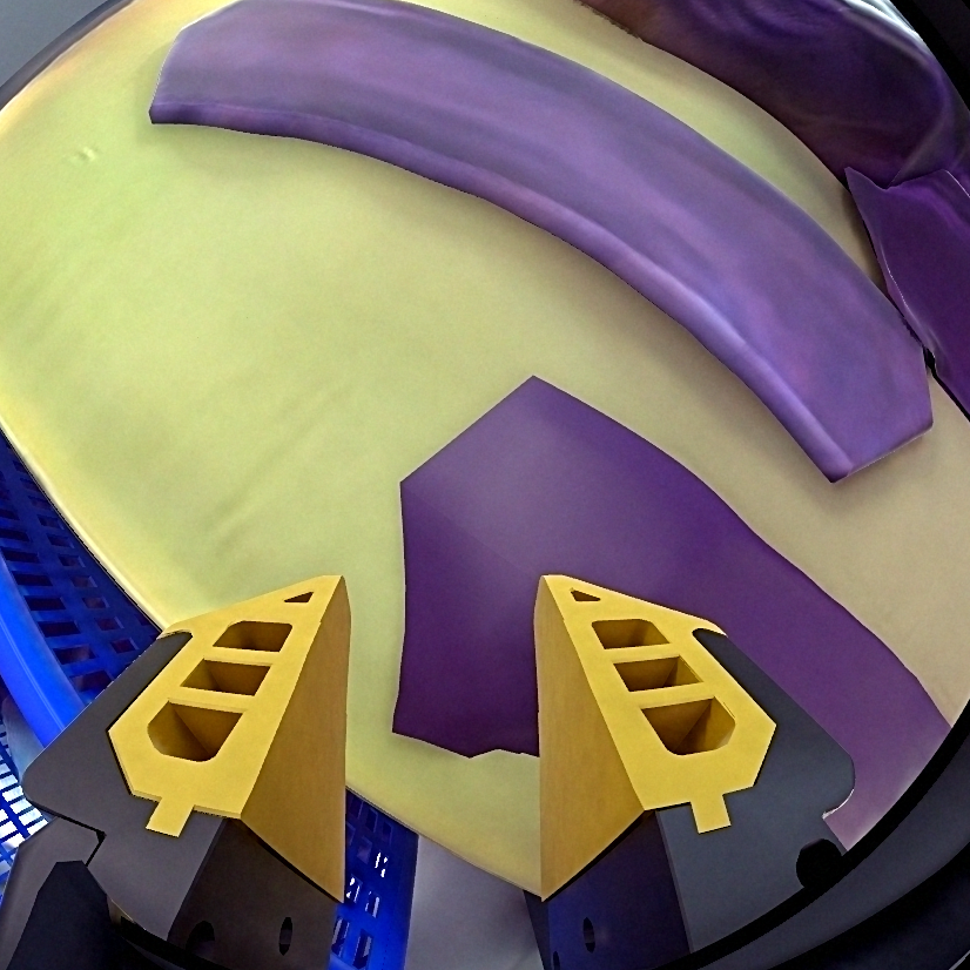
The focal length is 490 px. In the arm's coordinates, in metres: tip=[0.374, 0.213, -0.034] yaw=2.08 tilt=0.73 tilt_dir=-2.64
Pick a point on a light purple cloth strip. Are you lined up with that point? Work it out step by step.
Light purple cloth strip: pixel (264, 76)
Where the gripper would land if it went straight down: (440, 576)
Offset right in the picture: about -0.088 m
Offset up in the picture: about 0.234 m
Picture right, in the arm's axes = (cos(yaw), sin(yaw)) = (cos(2.08), sin(2.08)) = (-0.487, 0.873)
Picture up, in the arm's axes = (-sin(yaw), cos(yaw)) = (-0.873, -0.487)
Move = offset right * picture right + offset up * picture up = -0.088 * (-0.487, 0.873) + 0.234 * (-0.873, -0.487) = (-0.161, -0.191) m
New position = tip + move = (0.374, 0.213) + (-0.161, -0.191) = (0.213, 0.022) m
Distance to move = sqrt((-0.161)^2 + (-0.191)^2) = 0.250 m
Lined up (within 0.02 m)? 0.250 >= 0.02, so no
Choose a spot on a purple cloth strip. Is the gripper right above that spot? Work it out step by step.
Purple cloth strip: pixel (933, 264)
Where the gripper would land if it went straight down: (440, 576)
Offset right in the picture: about 0.278 m
Offset up in the picture: about 0.152 m
Picture right, in the arm's axes = (cos(yaw), sin(yaw)) = (cos(2.08), sin(2.08)) = (-0.487, 0.873)
Picture up, in the arm's axes = (-sin(yaw), cos(yaw)) = (-0.873, -0.487)
Move = offset right * picture right + offset up * picture up = 0.278 * (-0.487, 0.873) + 0.152 * (-0.873, -0.487) = (-0.268, 0.169) m
New position = tip + move = (0.374, 0.213) + (-0.268, 0.169) = (0.106, 0.382) m
Distance to move = sqrt((-0.268)^2 + 0.169^2) = 0.317 m
Lined up (within 0.02 m)? 0.317 >= 0.02, so no
